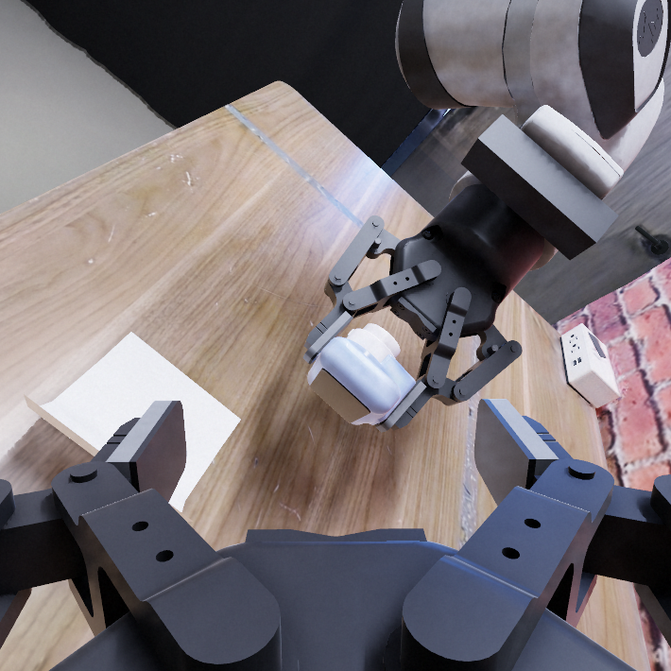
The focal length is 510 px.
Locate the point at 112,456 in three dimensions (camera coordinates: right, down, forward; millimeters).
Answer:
(-49, 27, 112)

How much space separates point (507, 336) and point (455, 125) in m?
1.380

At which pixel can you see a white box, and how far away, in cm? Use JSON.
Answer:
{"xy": [593, 357], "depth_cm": 84.4}

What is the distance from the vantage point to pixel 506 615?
60 millimetres

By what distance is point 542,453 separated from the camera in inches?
4.52

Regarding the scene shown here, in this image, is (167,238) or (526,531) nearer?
(526,531)

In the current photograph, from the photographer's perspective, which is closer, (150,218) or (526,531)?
(526,531)

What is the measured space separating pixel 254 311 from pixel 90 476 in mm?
376

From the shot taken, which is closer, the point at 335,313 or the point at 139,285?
the point at 335,313

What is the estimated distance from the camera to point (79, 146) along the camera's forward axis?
1.744m

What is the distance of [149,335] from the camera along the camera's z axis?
384mm

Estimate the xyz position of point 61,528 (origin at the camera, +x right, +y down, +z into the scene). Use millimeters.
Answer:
(-53, 37, 98)

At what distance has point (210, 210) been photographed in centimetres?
51.8

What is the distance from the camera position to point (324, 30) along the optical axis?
5.841ft

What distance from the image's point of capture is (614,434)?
811mm

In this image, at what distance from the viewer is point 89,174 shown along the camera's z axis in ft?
1.449

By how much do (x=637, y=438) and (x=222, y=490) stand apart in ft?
2.204

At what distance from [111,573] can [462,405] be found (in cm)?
56.1
